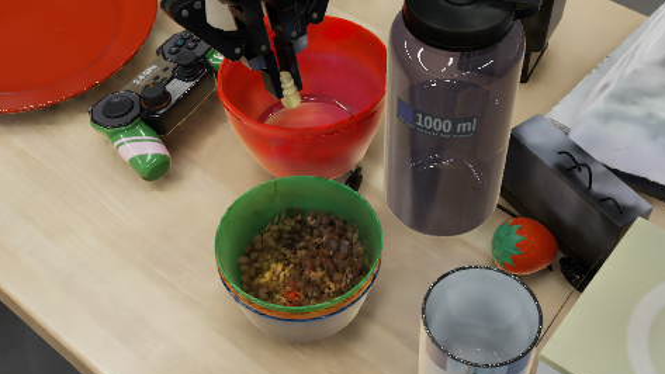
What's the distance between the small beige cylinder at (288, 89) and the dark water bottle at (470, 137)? 5.1 inches.
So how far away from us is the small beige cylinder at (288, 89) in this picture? 25.4 inches.
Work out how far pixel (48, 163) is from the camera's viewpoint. 31.1 inches.
